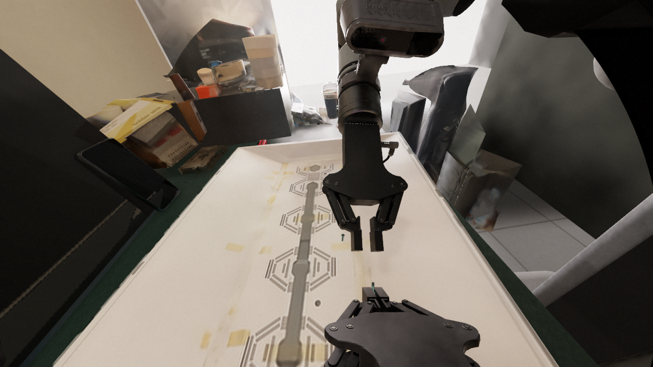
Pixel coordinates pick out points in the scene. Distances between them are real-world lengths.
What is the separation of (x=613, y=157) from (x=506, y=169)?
0.529 m

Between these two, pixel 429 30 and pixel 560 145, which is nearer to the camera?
pixel 429 30

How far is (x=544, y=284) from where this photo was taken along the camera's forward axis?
40.3 cm

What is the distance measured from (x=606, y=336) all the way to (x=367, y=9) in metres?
0.589

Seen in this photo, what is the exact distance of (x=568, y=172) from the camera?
1.147 metres

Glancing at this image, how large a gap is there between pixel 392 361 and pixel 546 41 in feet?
6.544

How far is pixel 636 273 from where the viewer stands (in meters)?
0.268

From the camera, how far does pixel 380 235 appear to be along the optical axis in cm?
18.3

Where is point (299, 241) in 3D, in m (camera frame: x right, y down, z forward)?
(-0.040, 0.086, 0.279)

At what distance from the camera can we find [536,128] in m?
1.301

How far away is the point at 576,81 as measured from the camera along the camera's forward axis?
106.6 centimetres

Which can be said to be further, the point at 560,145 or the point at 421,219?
the point at 560,145

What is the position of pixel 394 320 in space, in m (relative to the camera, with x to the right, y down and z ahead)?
(0.043, 0.087, 0.120)

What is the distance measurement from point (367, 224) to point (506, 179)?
3.843 ft

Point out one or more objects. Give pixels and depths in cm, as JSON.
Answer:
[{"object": "tape roll", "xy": [232, 68], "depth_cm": 56.5}, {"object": "black smartphone", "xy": [127, 162], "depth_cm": 38.4}, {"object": "yellow white package", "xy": [152, 108], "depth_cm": 53.7}]

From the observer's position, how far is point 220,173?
1.310 feet

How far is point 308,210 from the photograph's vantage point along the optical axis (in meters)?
0.328

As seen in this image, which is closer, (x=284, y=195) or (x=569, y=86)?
(x=284, y=195)
